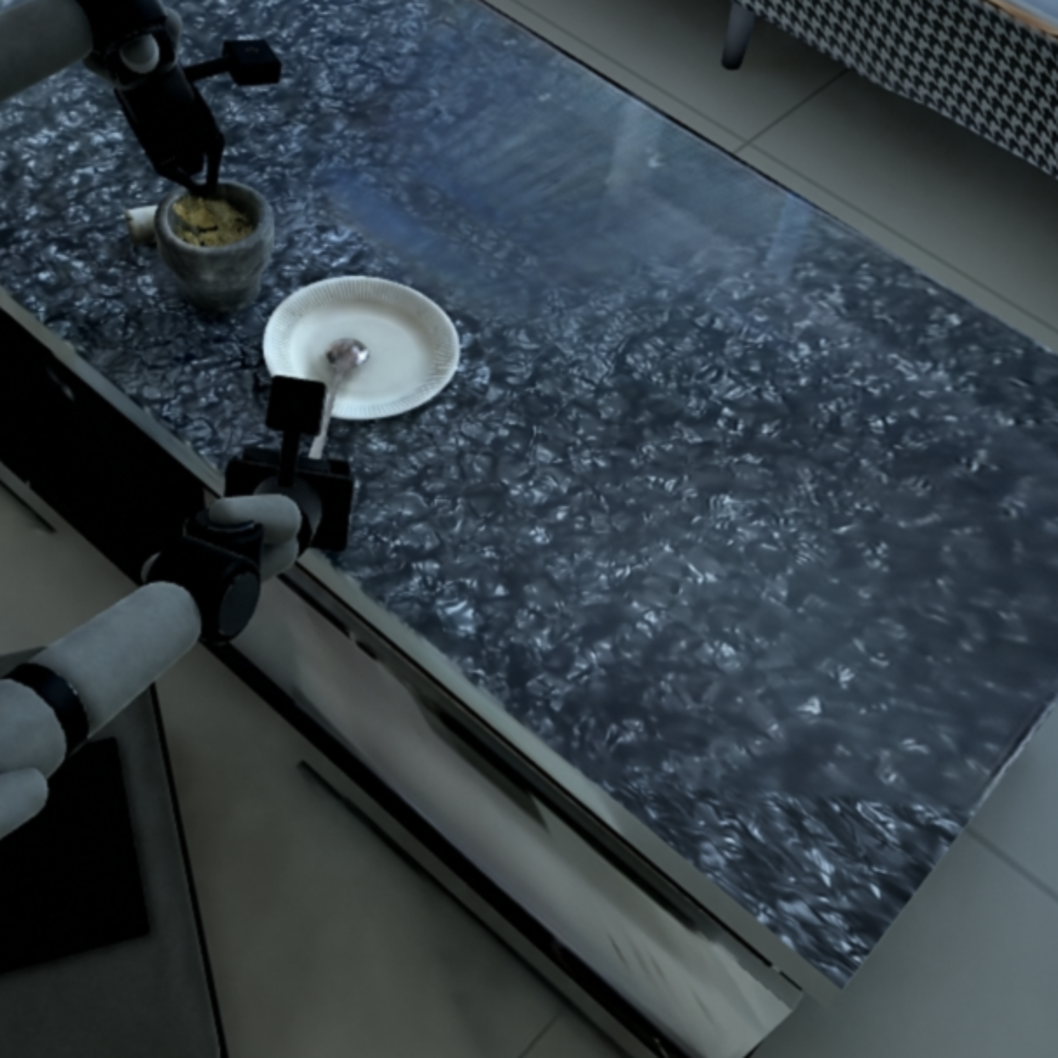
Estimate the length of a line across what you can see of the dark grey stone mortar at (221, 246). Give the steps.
Real size ≈ 10.6 cm
Edges: (157, 246), (274, 246)
Size in the image = 274 - 157 = 117 px
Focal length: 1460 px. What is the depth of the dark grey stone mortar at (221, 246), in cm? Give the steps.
Distance = focal length · real size / size in the image = 1460 · 10.6 / 117 = 132.3 cm
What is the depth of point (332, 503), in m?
1.17
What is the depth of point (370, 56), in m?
1.68
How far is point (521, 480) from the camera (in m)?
1.32
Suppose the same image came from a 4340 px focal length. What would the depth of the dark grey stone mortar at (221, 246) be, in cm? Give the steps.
Distance = focal length · real size / size in the image = 4340 · 10.6 / 117 = 393.2 cm
